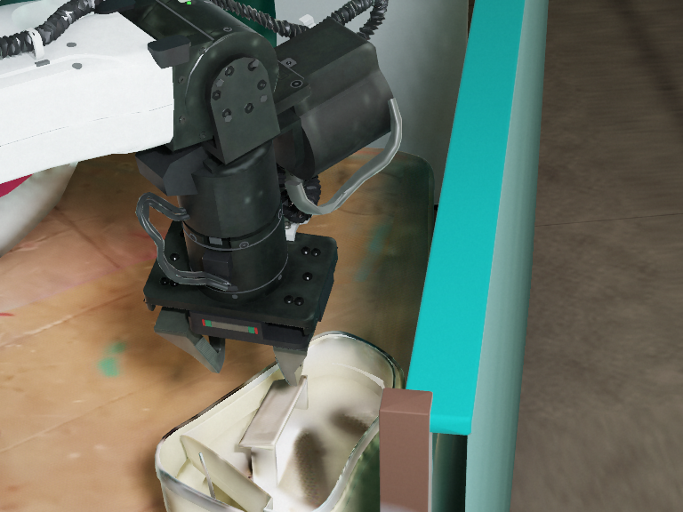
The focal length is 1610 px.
delta depth the spot at (x=348, y=428) vs the spot at (x=174, y=194) in centimeters?

23.9 cm

Camera-to-spot at (x=119, y=59) range in centimeters?

77.0 cm

I want to know how far the spot at (x=365, y=415) is from the camera. (Unit: centimeters)

109.7 cm

